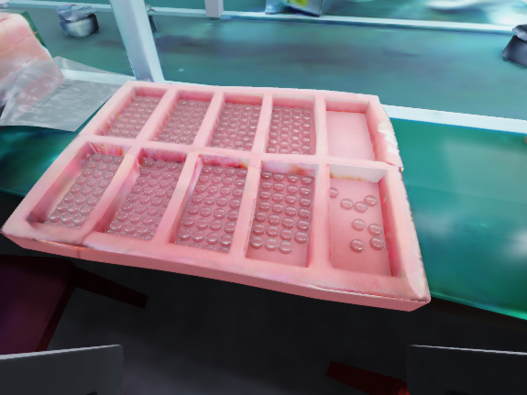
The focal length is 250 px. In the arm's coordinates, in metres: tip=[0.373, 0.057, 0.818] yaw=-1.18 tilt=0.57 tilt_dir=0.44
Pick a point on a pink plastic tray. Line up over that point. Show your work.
Pink plastic tray: pixel (182, 194)
Spot straight below the gripper: (246, 391)
Error right in the image ~ -0.071 m
Error up in the image ~ 0.180 m
Image right, in the arm's axes = (cos(yaw), sin(yaw)) = (cos(-1.18), sin(-1.18)) = (0.381, -0.925)
Image up, in the arm's axes = (-sin(yaw), cos(yaw)) = (0.925, 0.381)
Move = error right * image right + error up * image up = -0.071 * (0.381, -0.925) + 0.180 * (0.925, 0.381) = (0.139, 0.134) m
Goal = tip + move = (0.373, 0.057) + (0.139, 0.134) = (0.512, 0.191) m
Length of the move = sqrt(0.139**2 + 0.134**2) = 0.193 m
Already lined up (within 0.02 m)? 0.193 >= 0.02, so no
